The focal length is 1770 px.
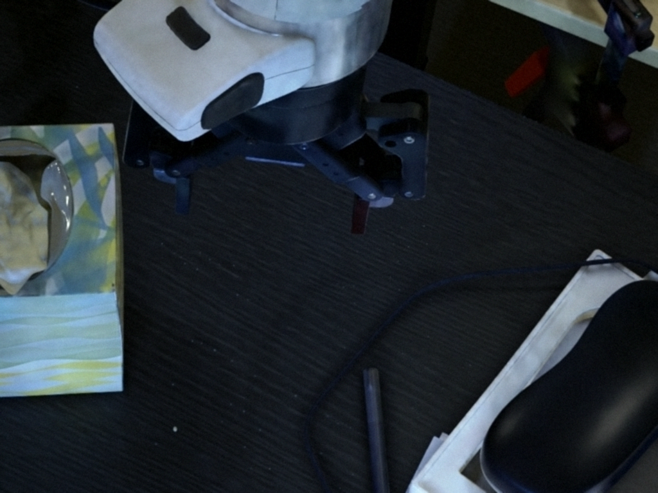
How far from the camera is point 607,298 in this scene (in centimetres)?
106.8

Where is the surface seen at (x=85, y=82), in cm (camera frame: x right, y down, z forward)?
(-16.2, -10.9, 117.7)

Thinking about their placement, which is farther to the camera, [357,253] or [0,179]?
[357,253]

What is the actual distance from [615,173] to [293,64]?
47.7 cm

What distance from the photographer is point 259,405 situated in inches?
42.26

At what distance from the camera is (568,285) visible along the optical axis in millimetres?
1108

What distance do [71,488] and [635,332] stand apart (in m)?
0.346

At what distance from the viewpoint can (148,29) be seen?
0.741 meters

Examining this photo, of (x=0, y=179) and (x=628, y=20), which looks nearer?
(x=0, y=179)

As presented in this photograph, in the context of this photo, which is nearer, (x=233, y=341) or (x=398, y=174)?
(x=398, y=174)

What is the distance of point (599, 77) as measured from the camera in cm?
123.4

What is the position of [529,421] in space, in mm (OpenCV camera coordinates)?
(116, 101, 1020)

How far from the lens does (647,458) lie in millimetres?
1074

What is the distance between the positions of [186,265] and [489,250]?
0.639 ft

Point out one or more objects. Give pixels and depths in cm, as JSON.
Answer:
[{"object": "dark pen like stick", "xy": [383, 486], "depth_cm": 104.3}]

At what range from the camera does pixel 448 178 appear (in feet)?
3.808

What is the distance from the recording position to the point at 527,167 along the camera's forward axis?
116.9 cm

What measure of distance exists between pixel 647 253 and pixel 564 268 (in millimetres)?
68
